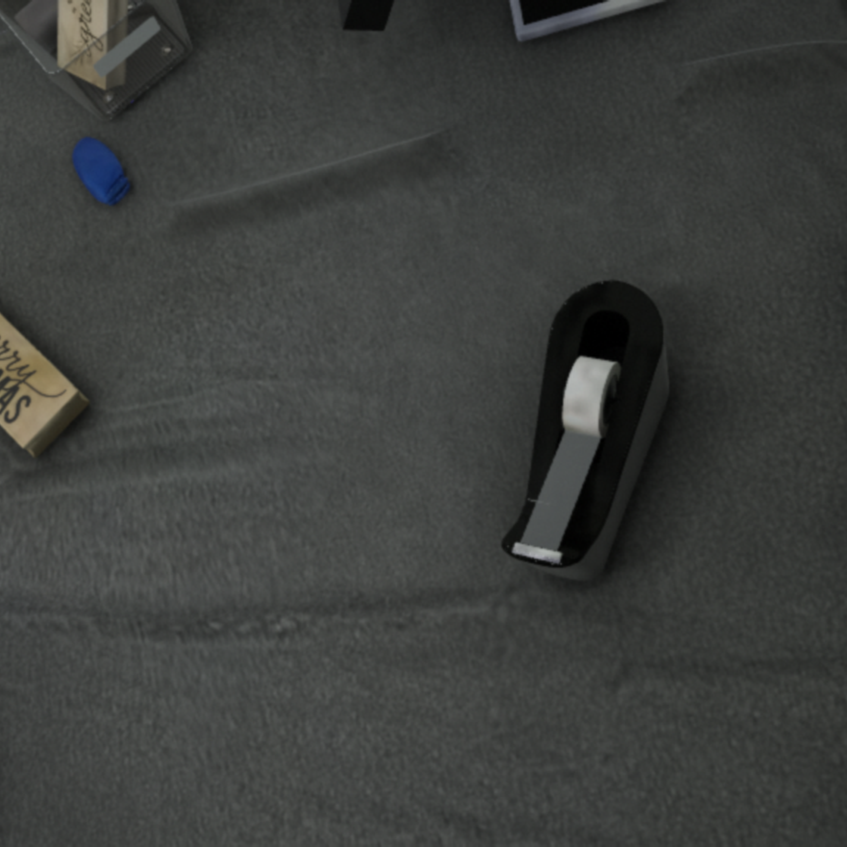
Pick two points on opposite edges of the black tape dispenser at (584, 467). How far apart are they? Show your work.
Actual size ≈ 16.5 cm
Edges: (560, 576), (627, 282)
Apparent size = √((627 − 560)² + (576 − 282)²) = 302 px
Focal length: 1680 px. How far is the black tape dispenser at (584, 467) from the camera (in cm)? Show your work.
Distance = focal length × actual size ÷ apparent size = 1680 × 16.5 ÷ 302 = 91.8 cm
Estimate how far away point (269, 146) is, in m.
1.10
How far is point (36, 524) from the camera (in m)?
1.05
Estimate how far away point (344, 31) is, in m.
1.11
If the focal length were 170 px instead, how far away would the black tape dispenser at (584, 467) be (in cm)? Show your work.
Distance = focal length × actual size ÷ apparent size = 170 × 16.5 ÷ 302 = 9.3 cm
